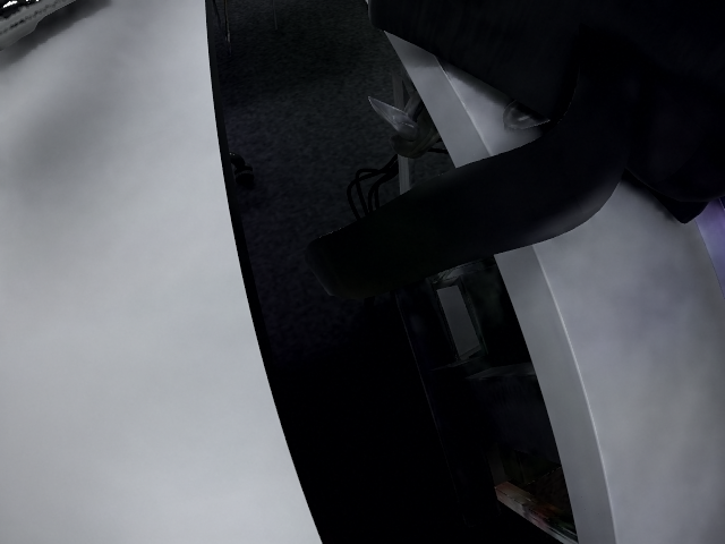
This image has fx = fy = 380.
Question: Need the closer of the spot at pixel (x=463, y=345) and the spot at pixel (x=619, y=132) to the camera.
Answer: the spot at pixel (x=619, y=132)

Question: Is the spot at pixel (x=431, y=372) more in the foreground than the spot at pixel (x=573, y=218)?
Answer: nope

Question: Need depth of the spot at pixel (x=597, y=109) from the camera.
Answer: ~6.1cm

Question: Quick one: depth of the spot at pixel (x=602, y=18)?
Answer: ~5.6cm

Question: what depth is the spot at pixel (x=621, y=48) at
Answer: ~5.8cm

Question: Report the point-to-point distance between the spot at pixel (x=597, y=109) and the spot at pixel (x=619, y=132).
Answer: ~0.6cm

